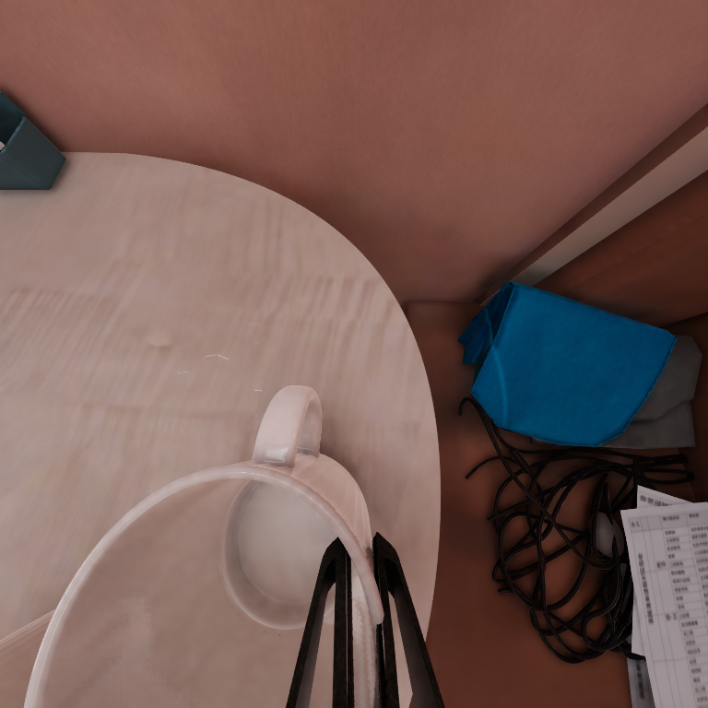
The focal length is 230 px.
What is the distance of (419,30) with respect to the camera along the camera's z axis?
7.10 inches

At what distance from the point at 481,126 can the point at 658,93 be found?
14.6 cm

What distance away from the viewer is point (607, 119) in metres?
0.227

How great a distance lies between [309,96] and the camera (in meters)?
0.218

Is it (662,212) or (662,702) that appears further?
(662,702)

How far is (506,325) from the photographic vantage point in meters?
0.378

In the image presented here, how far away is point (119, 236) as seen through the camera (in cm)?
23.5

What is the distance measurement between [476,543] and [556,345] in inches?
14.07

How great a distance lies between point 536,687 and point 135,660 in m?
0.581

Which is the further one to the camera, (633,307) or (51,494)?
(633,307)

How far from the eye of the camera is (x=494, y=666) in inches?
13.81

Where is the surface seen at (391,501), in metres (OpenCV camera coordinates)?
(0.026, 0.105, 0.166)

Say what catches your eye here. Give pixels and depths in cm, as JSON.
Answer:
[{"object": "black cables", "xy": [594, 646], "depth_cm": 35.0}, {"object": "white paper", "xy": [643, 495], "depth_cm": 36.3}, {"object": "blue cloth bag", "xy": [573, 383], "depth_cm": 39.5}]

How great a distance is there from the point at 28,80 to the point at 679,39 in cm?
54.9

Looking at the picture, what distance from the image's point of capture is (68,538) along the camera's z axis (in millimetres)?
159

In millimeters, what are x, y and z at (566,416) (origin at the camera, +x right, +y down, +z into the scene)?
(372, 109, 411)

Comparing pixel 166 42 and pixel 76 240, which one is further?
pixel 76 240

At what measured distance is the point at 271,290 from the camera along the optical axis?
21.6 cm
